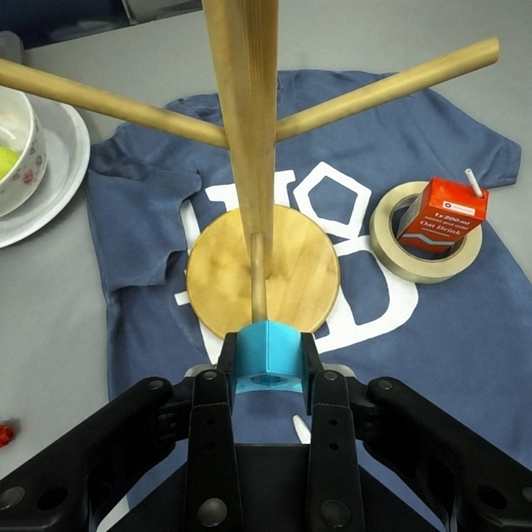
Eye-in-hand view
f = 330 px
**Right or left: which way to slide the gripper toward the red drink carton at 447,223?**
right

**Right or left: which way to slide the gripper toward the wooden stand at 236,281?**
left

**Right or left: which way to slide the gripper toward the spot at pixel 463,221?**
right

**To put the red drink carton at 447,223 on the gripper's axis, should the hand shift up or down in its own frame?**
up

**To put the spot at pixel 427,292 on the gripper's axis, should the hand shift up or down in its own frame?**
down

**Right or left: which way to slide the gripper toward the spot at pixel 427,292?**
right

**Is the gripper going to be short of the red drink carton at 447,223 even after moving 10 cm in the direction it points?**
Yes

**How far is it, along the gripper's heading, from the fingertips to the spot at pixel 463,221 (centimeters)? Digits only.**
14

